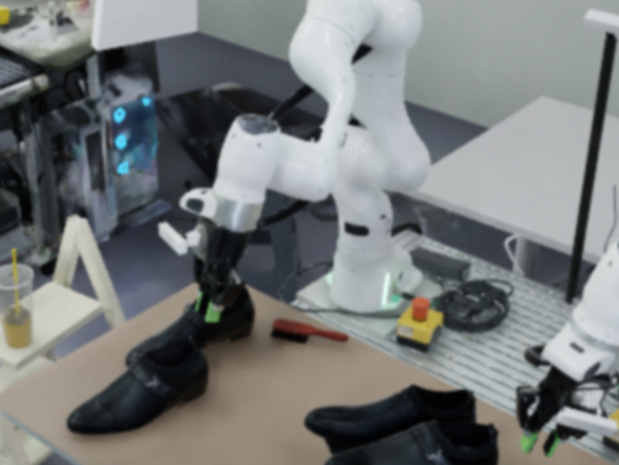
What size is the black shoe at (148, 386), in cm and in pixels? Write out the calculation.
True size: about 27.6 cm
Endpoints: (68, 429), (206, 356)
Apparent size = sqrt((206 - 68)^2 + (429 - 356)^2) = 156 px
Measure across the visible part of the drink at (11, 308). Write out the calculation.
True size: about 18.9 cm
Endpoints: (11, 264), (11, 347)
Apparent size = 347 - 264 = 83 px
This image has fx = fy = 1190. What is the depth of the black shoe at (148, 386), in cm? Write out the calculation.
Distance = focal length * true size / apparent size = 1190 * 27.6 / 156 = 210.5 cm
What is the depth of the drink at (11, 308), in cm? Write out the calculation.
Distance = focal length * true size / apparent size = 1190 * 18.9 / 83 = 271.0 cm
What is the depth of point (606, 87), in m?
2.165
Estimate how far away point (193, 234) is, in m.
1.952
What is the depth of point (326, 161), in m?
1.962
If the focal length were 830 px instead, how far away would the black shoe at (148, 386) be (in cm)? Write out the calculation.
Distance = focal length * true size / apparent size = 830 * 27.6 / 156 = 146.8 cm
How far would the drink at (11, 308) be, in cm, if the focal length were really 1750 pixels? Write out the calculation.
Distance = focal length * true size / apparent size = 1750 * 18.9 / 83 = 398.5 cm
